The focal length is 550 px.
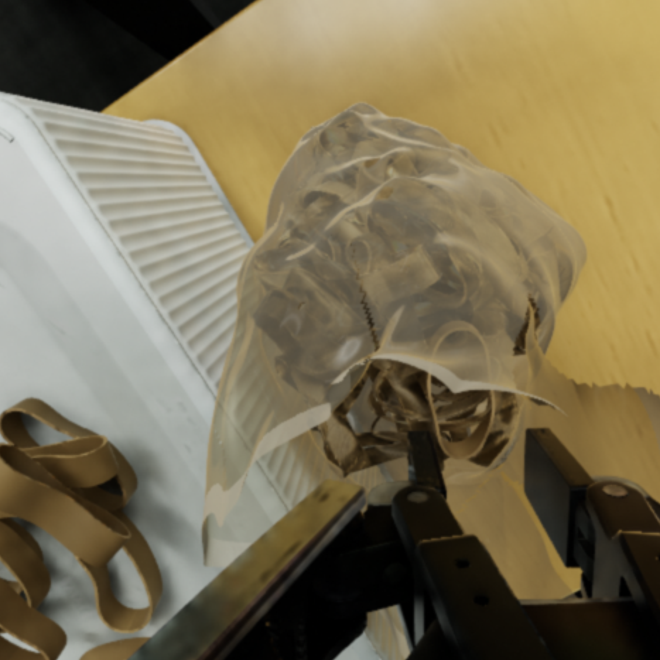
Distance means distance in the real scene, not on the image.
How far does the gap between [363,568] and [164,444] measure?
12.1 cm

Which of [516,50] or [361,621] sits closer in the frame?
[361,621]

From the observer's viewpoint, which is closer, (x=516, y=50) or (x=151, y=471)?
(x=151, y=471)

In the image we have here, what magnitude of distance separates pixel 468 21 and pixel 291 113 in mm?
117

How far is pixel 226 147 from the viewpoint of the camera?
13.44 inches

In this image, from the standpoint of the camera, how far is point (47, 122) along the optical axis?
0.642 ft

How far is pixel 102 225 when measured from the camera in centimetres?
19.8

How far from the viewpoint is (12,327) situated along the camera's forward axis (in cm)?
21.3

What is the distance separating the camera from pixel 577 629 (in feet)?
0.273

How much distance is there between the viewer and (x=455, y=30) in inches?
12.46

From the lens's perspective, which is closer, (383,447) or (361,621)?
(361,621)

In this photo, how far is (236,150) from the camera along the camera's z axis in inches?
13.44

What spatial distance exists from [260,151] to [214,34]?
2.79 inches

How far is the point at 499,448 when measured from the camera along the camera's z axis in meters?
0.226

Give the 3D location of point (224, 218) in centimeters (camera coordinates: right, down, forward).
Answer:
(-6.3, -6.8, 33.4)

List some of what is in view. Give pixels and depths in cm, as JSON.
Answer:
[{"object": "rubber band", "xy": [16, 619], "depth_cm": 20.6}]

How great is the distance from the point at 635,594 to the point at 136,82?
1159 millimetres

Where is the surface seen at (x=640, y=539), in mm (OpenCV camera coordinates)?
(55, 37, 94)
